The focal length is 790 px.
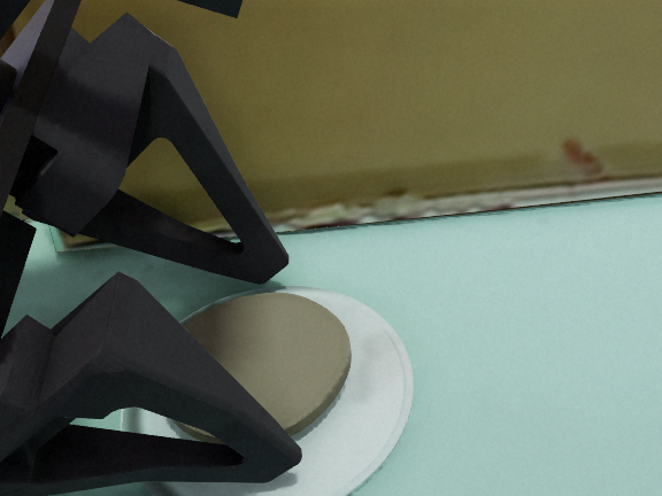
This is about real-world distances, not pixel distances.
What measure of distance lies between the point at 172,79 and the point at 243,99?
56mm

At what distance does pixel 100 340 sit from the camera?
0.137 meters

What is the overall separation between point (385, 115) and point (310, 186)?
0.036 meters

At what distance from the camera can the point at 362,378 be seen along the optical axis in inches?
9.11

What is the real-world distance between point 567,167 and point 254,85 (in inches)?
4.42

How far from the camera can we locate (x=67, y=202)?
16.9 centimetres

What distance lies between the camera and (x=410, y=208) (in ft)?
0.928

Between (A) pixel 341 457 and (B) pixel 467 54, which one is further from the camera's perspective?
(B) pixel 467 54

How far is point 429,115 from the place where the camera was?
0.269 meters

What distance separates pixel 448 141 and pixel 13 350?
0.555 ft

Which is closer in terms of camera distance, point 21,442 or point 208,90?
point 21,442

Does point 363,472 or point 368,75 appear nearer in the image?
point 363,472

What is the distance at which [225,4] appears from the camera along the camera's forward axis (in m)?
0.131

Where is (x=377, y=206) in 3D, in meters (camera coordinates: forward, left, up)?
(0.282, -0.017, 0.015)

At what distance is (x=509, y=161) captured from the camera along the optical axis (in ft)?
0.906

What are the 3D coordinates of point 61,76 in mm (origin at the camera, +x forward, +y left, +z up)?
(177, 61, 39)

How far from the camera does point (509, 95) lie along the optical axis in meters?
0.267

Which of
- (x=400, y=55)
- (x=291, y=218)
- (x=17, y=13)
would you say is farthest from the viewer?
(x=291, y=218)

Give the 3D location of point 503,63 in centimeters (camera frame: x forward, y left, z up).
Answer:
(26.2, -5.7, 6.1)

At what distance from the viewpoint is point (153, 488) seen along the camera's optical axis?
0.210m

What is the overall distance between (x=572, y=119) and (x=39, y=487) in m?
0.201

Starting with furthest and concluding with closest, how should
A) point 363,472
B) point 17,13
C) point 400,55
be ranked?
1. point 400,55
2. point 363,472
3. point 17,13

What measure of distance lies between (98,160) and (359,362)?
4.11 inches
